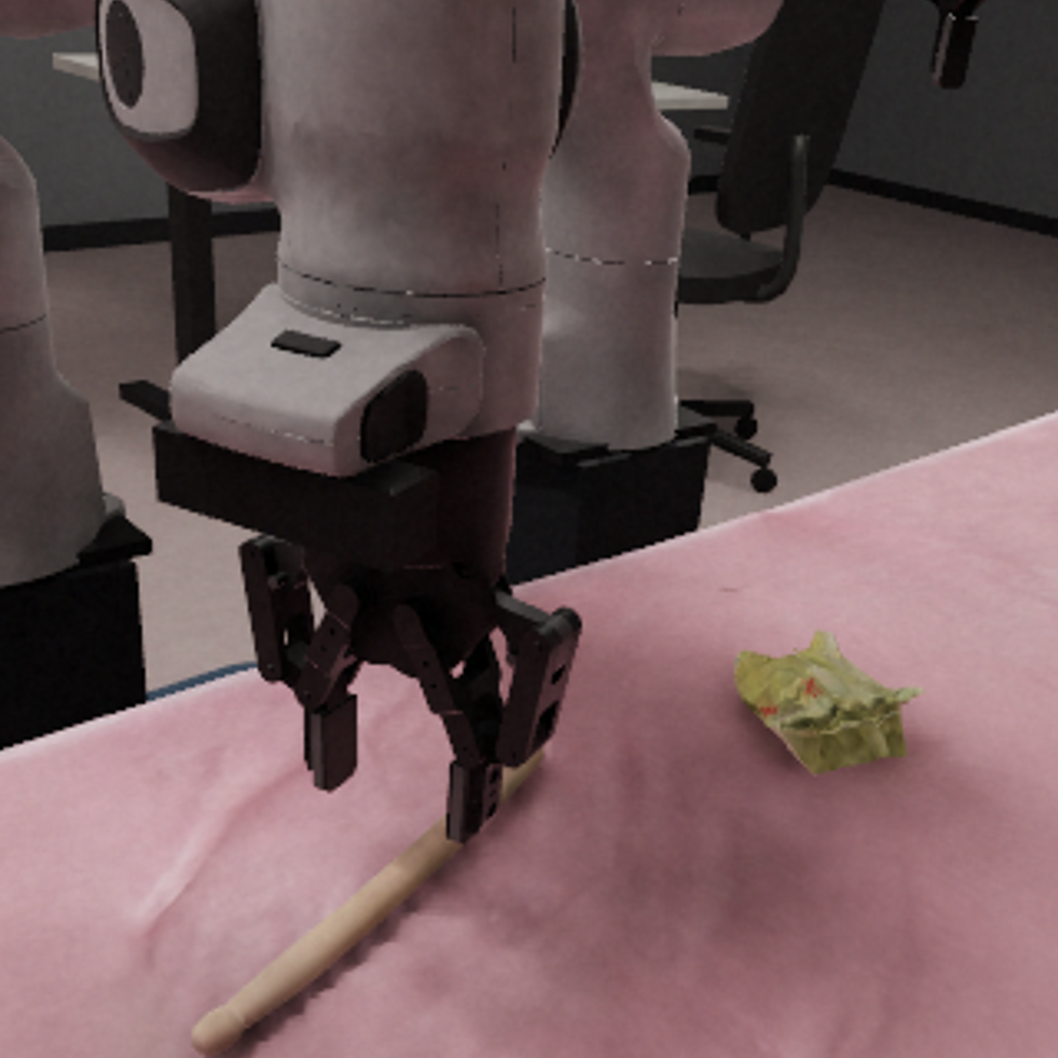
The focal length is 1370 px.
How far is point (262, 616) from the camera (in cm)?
53.1
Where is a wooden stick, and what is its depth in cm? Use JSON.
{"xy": [319, 950], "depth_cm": 52.0}
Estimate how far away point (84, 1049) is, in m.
0.484
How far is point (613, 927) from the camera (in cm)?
57.0
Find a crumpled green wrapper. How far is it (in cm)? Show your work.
Pixel: (808, 695)
Opposite edges: (740, 651), (905, 755)
Size in pixels = √((905 - 740)² + (755 - 651)²) = 195 px
Physical size ≈ 10.8 cm
Depth = focal length × physical size / size in pixels = 1370 × 10.8 / 195 = 75.9 cm
